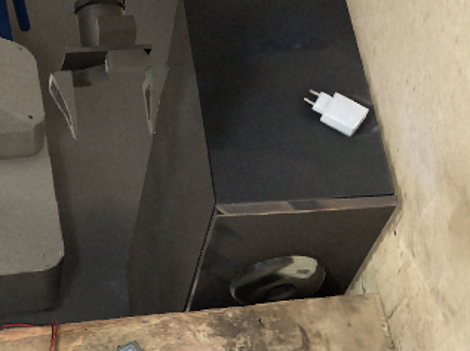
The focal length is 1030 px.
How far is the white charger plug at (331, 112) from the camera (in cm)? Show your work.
Actual size ≈ 5.1 cm
Endpoints: (325, 124), (341, 95)
Size in the image = √((341 − 325)² + (124 − 95)²) = 33 px
Distance from the camera = focal length × actual size / size in the image = 1030 × 5.1 / 33 = 159.2 cm
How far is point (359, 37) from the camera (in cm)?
158.4
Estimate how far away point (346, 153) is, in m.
1.47
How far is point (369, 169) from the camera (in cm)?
146.1
